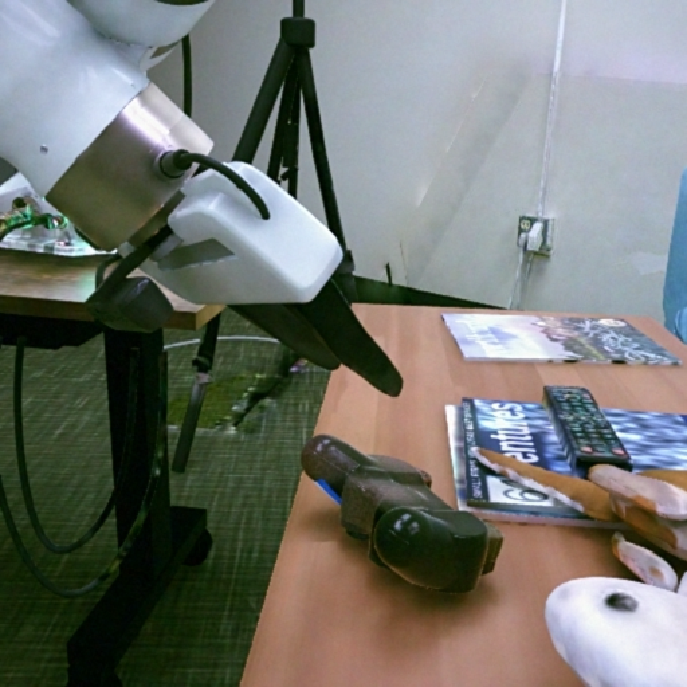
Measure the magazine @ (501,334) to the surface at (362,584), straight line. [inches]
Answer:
Approximately 22.6 inches.
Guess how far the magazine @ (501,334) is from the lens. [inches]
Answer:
Approximately 38.2 inches.
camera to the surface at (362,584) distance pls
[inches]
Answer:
Approximately 17.9 inches.
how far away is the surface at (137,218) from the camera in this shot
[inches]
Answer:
Approximately 15.6 inches.
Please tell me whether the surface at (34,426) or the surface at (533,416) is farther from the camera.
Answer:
The surface at (34,426).
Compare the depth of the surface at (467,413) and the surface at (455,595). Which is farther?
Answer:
The surface at (467,413).
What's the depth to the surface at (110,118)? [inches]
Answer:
Approximately 15.0 inches.
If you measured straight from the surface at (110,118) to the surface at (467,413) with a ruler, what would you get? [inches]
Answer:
Approximately 16.8 inches.
